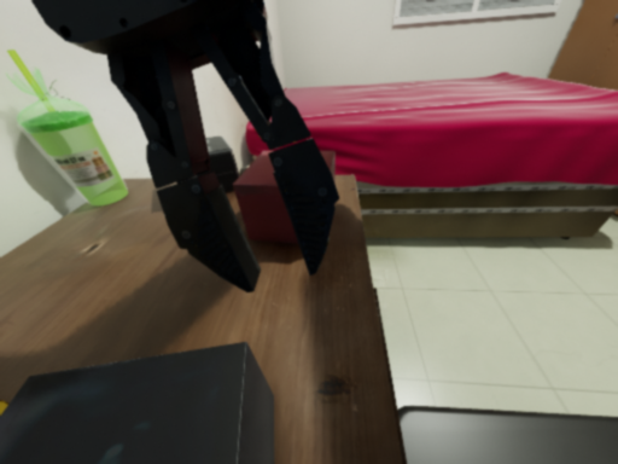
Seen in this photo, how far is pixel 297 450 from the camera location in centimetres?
15.5

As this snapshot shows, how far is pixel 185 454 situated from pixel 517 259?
1684 millimetres

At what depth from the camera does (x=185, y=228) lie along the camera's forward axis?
0.433 feet

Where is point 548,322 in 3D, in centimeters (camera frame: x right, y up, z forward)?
(102.2, -38.3, 99.9)

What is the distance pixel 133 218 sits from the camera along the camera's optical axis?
39.2cm

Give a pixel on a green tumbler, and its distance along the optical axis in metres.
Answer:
(87, 164), 0.385 metres

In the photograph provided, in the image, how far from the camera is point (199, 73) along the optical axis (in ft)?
2.72

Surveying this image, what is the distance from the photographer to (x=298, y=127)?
114 mm

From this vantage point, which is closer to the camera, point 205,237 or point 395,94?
point 205,237

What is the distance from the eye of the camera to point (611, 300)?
1.06m

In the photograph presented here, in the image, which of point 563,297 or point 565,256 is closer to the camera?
point 563,297

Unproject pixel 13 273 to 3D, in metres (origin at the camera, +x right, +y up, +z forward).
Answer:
(-0.382, -0.054, 0.304)

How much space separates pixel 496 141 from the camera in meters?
1.00

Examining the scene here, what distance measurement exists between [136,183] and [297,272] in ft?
1.46

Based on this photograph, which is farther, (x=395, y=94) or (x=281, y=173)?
(x=395, y=94)

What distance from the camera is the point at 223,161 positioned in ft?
1.33

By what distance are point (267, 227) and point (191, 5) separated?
0.24m

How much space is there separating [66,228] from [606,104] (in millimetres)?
1970
